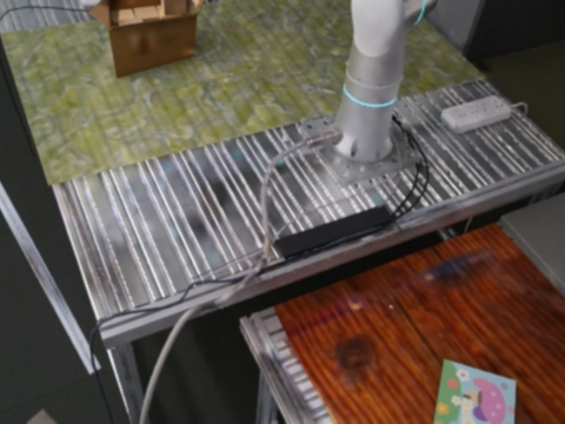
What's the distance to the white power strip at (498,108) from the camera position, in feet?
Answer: 5.2 ft
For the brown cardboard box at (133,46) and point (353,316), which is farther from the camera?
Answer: The brown cardboard box at (133,46)
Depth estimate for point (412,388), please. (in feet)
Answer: 3.9 ft
